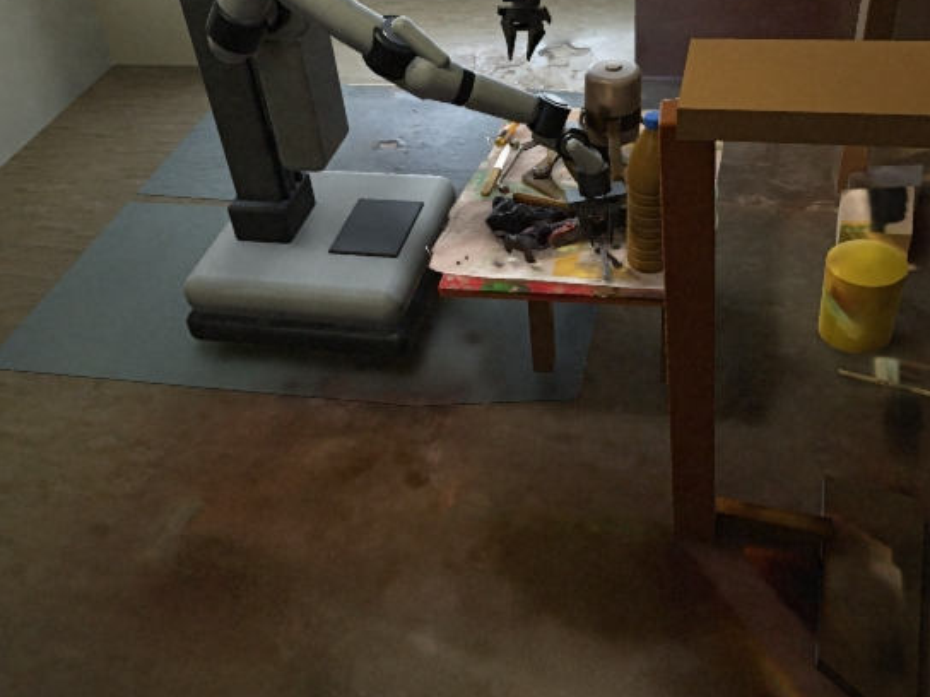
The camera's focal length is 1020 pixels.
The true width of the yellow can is 0.14m.
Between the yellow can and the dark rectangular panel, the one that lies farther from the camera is the yellow can.
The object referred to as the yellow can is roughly 0.22m long.
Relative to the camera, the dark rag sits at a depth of 1.91m.
